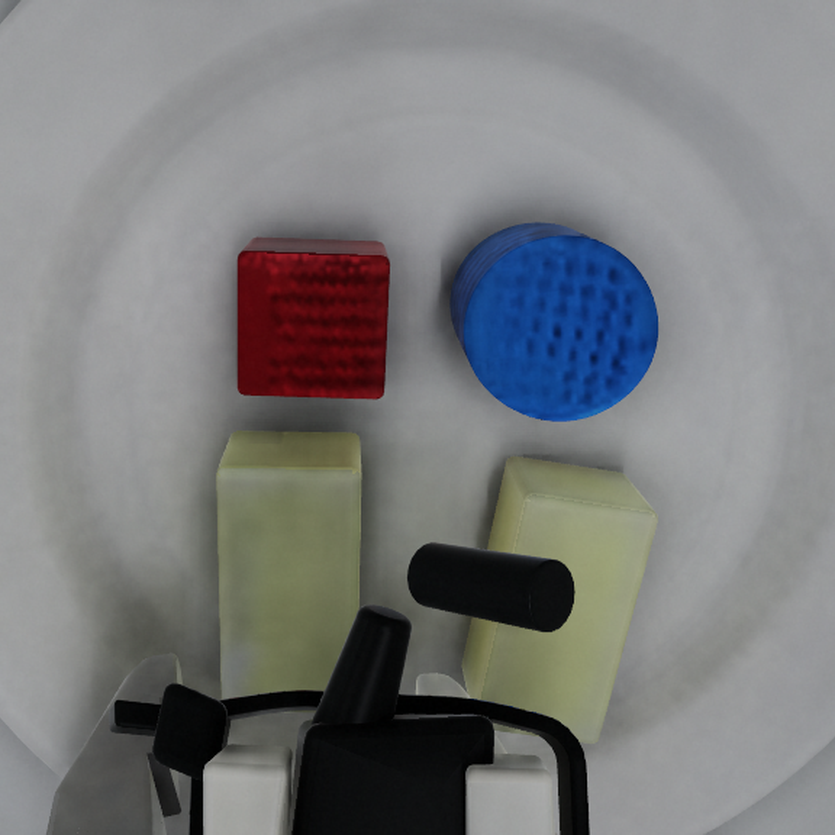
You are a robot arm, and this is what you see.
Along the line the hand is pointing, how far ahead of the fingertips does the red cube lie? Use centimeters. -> 2.5 centimeters
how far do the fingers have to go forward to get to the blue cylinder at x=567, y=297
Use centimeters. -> 2.6 centimeters
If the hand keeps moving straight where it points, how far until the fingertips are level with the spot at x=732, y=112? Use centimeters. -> 4.9 centimeters
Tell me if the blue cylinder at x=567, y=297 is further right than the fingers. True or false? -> True
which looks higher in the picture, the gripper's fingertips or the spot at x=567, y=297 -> The spot at x=567, y=297
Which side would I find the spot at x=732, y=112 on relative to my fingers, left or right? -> Right
